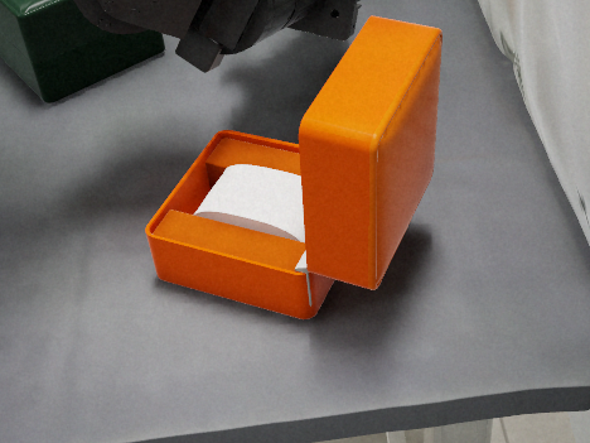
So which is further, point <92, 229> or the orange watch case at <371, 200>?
Point <92, 229>
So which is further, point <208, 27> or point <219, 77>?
Point <219, 77>
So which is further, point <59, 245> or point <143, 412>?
Point <59, 245>
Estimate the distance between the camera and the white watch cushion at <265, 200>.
Approximately 54.1 cm
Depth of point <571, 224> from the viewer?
Approximately 56.5 cm
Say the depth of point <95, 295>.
Approximately 55.6 cm
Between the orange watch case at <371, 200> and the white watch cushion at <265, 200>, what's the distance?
Approximately 11.2 cm
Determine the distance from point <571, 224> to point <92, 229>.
Approximately 29.0 cm
